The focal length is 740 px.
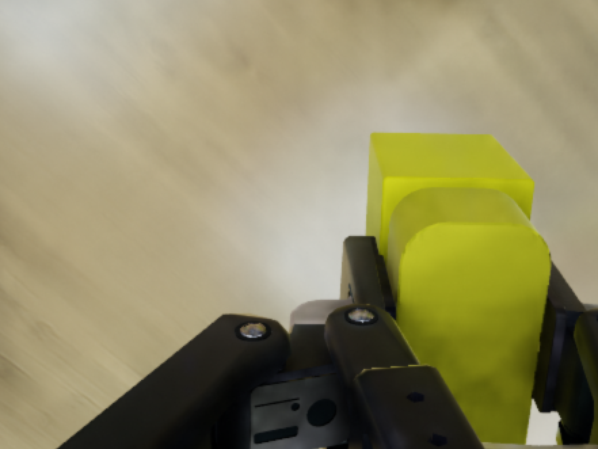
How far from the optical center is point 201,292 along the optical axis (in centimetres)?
29.0

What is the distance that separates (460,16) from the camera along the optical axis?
251 mm

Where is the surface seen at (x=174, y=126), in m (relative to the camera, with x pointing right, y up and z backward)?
(-0.044, 0.035, -0.265)

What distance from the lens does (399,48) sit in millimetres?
255

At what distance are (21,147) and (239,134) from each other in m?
0.077

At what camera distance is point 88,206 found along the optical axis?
276mm

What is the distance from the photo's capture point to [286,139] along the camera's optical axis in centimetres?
26.7

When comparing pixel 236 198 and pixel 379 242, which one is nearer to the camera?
pixel 379 242

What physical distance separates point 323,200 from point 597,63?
0.355 ft

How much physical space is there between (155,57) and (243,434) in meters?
0.168

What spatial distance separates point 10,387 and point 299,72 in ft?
0.567

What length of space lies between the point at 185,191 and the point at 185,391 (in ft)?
0.578

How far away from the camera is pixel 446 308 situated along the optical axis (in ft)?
0.455

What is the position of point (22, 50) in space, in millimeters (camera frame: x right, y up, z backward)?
(-94, 59, -255)

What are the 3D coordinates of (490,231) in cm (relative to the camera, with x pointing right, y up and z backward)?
(3.4, -0.1, -13.3)

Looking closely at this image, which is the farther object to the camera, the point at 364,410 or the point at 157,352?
the point at 157,352

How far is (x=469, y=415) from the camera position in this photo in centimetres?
14.7

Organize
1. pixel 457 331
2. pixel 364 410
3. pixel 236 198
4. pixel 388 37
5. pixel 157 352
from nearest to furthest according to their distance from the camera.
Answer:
pixel 364 410, pixel 457 331, pixel 388 37, pixel 236 198, pixel 157 352

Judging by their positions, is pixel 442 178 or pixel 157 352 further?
pixel 157 352

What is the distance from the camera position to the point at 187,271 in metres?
0.286

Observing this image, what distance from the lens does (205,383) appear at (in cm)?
10.5

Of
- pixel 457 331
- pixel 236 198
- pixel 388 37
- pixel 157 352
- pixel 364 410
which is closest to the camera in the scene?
pixel 364 410

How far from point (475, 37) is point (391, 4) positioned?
0.031 metres
